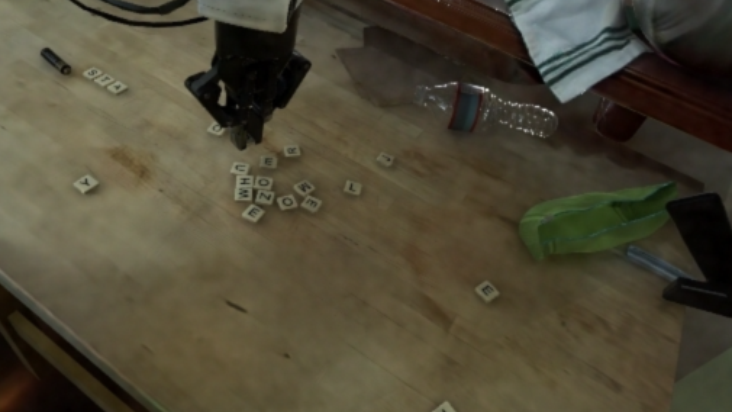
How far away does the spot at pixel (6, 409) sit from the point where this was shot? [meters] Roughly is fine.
1.18 metres
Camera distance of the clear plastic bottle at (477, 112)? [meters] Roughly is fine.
0.68 metres
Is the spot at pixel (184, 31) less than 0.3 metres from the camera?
no
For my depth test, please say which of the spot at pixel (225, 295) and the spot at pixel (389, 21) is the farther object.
the spot at pixel (389, 21)
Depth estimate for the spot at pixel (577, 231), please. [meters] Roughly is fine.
0.62 metres
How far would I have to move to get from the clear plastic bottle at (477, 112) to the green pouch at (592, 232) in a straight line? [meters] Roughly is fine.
0.21 metres
